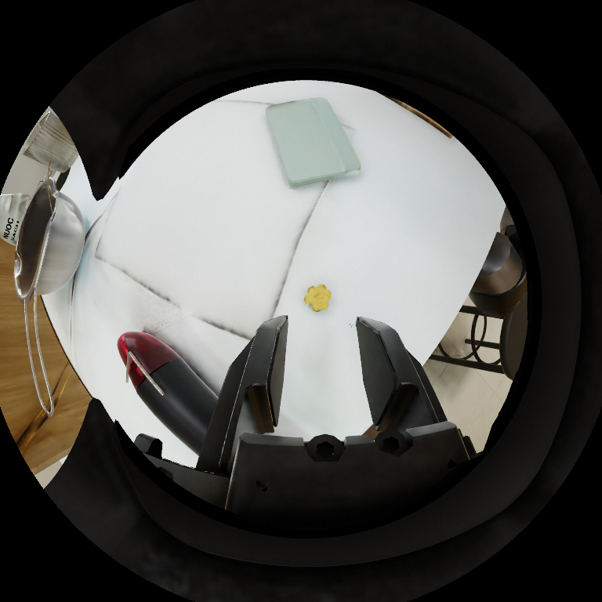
Checking: how far is the pale green slab located at (307, 161) from my camera right now? Answer in mm.
133 mm.
Checking: how far is the spot at (366, 370) from my camera right now? Answer in mm.
85 mm.
Checking: how far is the spot at (320, 71) from my camera right now? Answer in mm.
9 mm.
